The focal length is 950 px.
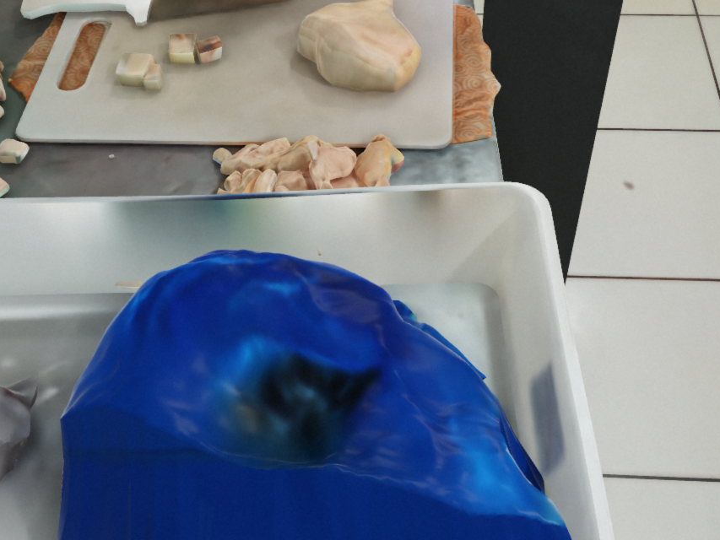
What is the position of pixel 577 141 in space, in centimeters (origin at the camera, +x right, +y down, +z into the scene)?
(25.5, -15.0, 111.2)

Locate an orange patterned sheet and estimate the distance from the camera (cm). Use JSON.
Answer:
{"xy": [466, 105], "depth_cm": 80.3}

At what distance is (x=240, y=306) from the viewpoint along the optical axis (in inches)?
21.26

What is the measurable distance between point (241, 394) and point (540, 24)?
2.066 ft

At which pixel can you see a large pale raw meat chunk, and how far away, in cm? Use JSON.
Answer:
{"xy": [385, 50], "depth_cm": 80.3}

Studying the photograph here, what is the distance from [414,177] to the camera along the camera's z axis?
0.756 m

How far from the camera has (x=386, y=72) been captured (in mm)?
792

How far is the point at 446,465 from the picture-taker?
0.484m

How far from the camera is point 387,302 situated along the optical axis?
0.556 m

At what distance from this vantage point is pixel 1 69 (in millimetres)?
859

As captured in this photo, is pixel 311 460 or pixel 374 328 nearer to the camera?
pixel 311 460

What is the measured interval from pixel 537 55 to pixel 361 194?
0.476 metres

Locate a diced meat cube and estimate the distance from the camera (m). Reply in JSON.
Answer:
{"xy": [177, 53], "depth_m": 0.836}

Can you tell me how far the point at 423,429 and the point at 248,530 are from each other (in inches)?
4.10

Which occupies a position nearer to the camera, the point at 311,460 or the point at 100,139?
the point at 311,460

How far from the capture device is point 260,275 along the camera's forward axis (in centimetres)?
55.2

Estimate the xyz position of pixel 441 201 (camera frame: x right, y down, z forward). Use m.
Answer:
(0.055, -0.047, 0.643)

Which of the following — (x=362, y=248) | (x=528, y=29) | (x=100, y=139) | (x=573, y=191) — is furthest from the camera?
(x=573, y=191)

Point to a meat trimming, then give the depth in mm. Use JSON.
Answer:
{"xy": [342, 167], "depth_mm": 718}

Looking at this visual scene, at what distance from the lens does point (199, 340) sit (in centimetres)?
53.5
